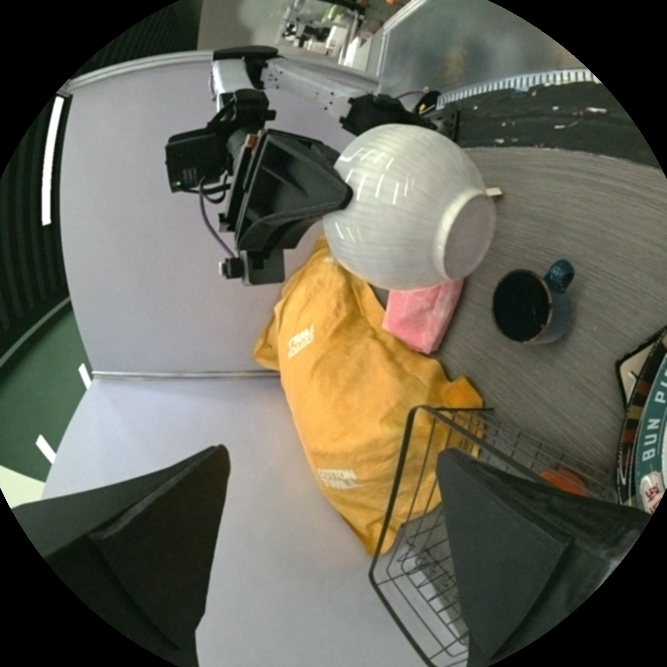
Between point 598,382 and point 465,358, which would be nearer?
point 598,382

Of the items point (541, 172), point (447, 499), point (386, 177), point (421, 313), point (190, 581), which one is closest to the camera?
point (190, 581)

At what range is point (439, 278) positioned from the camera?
0.453 ft

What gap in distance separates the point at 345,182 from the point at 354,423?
354 millimetres

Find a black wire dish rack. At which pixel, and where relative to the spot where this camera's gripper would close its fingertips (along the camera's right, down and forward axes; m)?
[405,442], offset (0.085, 0.070, 0.191)

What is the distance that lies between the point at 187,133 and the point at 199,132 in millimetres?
14

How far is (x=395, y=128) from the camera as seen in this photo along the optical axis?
0.105m

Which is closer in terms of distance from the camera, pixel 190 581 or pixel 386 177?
pixel 190 581

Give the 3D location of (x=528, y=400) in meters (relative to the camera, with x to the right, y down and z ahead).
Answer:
(0.224, 0.078, 0.225)

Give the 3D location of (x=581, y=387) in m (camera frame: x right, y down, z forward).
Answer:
(0.247, 0.054, 0.161)

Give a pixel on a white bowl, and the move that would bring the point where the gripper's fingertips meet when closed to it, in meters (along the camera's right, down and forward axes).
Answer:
(399, 204), offset (0.031, -0.120, 0.024)

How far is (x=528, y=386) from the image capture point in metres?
0.227

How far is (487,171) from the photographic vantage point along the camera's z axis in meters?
0.253

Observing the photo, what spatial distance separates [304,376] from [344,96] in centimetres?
53.2

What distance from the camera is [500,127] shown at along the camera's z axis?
0.682ft

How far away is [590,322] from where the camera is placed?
0.506 feet

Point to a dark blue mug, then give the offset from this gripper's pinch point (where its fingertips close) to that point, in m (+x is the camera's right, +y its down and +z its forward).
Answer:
(538, 309), offset (0.220, -0.084, 0.128)

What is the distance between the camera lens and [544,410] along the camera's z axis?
0.661ft

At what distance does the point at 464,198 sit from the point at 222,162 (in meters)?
0.226

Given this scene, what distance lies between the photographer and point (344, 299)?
57.2cm
